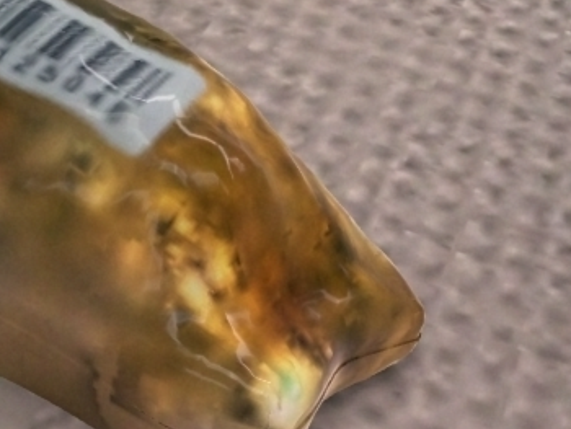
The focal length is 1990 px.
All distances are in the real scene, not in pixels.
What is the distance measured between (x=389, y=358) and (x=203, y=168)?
52 millimetres

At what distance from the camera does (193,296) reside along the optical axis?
0.923 ft

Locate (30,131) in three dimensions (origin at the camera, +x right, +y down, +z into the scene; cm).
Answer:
(-3.7, -1.2, 28.6)

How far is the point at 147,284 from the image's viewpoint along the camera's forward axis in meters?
0.281

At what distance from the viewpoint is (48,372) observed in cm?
29.1

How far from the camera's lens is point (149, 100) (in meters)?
0.287

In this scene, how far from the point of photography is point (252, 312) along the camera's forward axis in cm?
28.6

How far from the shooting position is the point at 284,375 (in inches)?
11.12

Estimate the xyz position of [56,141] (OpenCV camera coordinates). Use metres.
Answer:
(-0.033, -0.011, 0.285)

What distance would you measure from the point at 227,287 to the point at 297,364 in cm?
1.5

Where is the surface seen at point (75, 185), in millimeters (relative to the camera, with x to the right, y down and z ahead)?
(-30, -4, 284)

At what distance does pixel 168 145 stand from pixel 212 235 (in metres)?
0.014

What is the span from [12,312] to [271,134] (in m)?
0.049

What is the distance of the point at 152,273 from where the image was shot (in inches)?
11.07

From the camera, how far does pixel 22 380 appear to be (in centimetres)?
29.6

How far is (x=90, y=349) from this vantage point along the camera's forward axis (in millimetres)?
284
